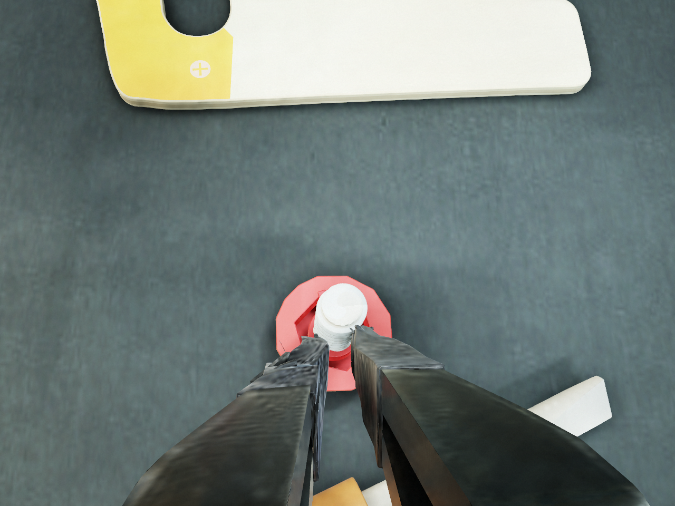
[request] what is distance of the spot at pixel x=132, y=177 to the camera
[centimeters] Digits only.
[reply] 20.2
[request] Does the camera see the spot at pixel x=237, y=152 at a greater distance than the spot at pixel x=345, y=329?
[reply] yes
[request] What's the distance between the spot at pixel x=502, y=327 and the spot at pixel x=132, y=177? [centimeters] Digits only.
[reply] 12.7
[request] distance camera the spot at pixel x=502, y=327
[centimeters] Digits only.
[reply] 19.5
[request] What is the true 3D distance from the spot at pixel x=249, y=76 to the spot at pixel x=345, y=329? [centimeters] Digits only.
[reply] 10.4
